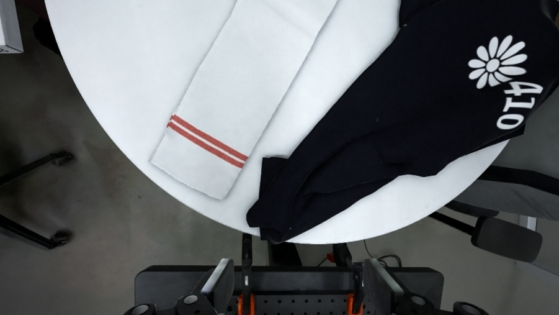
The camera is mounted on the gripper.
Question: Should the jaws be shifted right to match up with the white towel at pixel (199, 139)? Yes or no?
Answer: no

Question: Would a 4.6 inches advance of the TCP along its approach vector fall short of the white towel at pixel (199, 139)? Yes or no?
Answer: yes

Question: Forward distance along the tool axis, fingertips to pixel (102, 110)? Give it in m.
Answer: 0.188 meters

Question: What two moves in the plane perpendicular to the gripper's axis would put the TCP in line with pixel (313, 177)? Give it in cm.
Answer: right by 3.8 centimeters, up by 4.4 centimeters

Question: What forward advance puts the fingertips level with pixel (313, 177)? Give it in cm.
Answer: 20.1 centimeters

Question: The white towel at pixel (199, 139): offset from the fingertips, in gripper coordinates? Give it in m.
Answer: left by 0.155 meters, up by 0.108 meters, forward by 0.204 meters

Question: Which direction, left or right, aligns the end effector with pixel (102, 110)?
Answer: left

